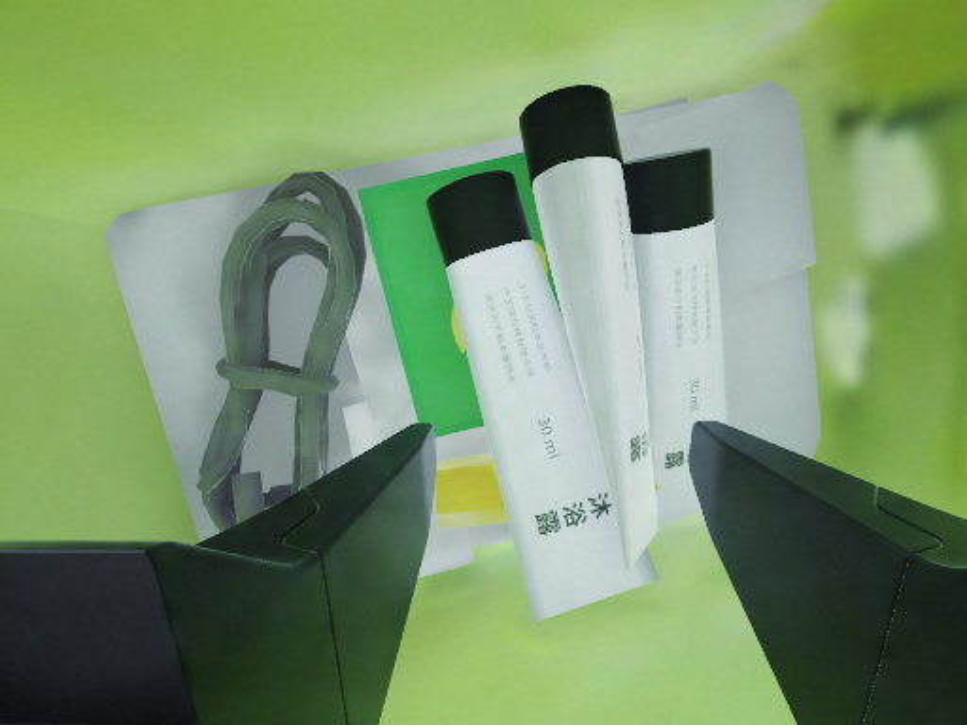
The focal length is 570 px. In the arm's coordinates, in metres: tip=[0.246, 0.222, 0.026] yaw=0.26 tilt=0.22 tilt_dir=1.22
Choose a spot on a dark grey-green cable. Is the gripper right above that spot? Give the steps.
Dark grey-green cable: pixel (248, 278)
Spot straight below the gripper: (533, 407)
Gap right in the picture: about -0.075 m
Gap up in the picture: about 0.033 m
Picture right, in the arm's axes = (cos(yaw), sin(yaw)) = (cos(0.26), sin(0.26)) = (0.966, 0.257)
Picture up, in the arm's axes = (-sin(yaw), cos(yaw)) = (-0.257, 0.966)
Move = gap right * picture right + gap up * picture up = -0.075 * (0.966, 0.257) + 0.033 * (-0.257, 0.966) = (-0.081, 0.013) m
Target = tip + move = (0.246, 0.222) + (-0.081, 0.013) = (0.165, 0.235) m
Length of the move = sqrt((-0.081)^2 + 0.013^2) = 0.082 m
Lined up (within 0.02 m)? 0.082 >= 0.02, so no
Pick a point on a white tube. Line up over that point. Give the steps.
White tube: pixel (603, 244)
Spot straight below the gripper: (533, 407)
Gap right in the picture: about 0.017 m
Gap up in the picture: about 0.040 m
Picture right, in the arm's axes = (cos(yaw), sin(yaw)) = (cos(0.26), sin(0.26)) = (0.966, 0.257)
Picture up, in the arm's axes = (-sin(yaw), cos(yaw)) = (-0.257, 0.966)
Move = gap right * picture right + gap up * picture up = 0.017 * (0.966, 0.257) + 0.040 * (-0.257, 0.966) = (0.006, 0.043) m
Target = tip + move = (0.246, 0.222) + (0.006, 0.043) = (0.252, 0.265) m
Length of the move = sqrt(0.006^2 + 0.043^2) = 0.043 m
Already lined up (within 0.02 m)? 0.043 >= 0.02, so no
